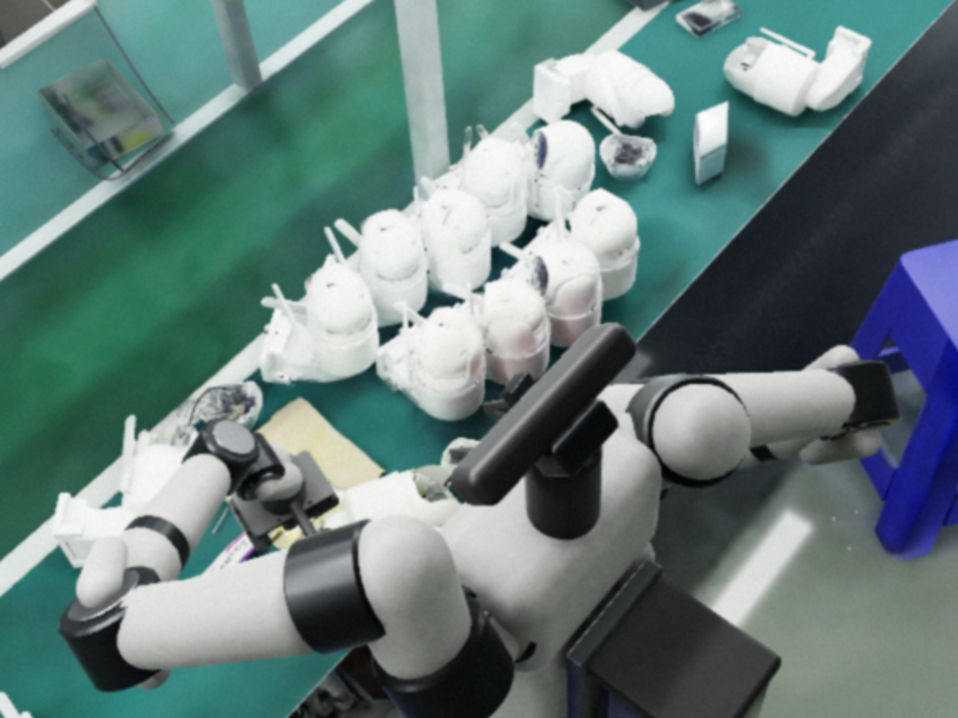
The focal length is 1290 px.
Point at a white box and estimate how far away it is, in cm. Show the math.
Location: (705, 154)
Opposite edges: (710, 108), (710, 178)
Span in pixels = 178 − 108 = 70 px
Physical span ≈ 11.2 cm
Distance from the camera = focal length × physical span ÷ span in pixels = 1290 × 11.2 ÷ 70 = 206.4 cm
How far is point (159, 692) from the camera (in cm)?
157.0
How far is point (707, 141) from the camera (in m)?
2.008
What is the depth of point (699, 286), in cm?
290.0
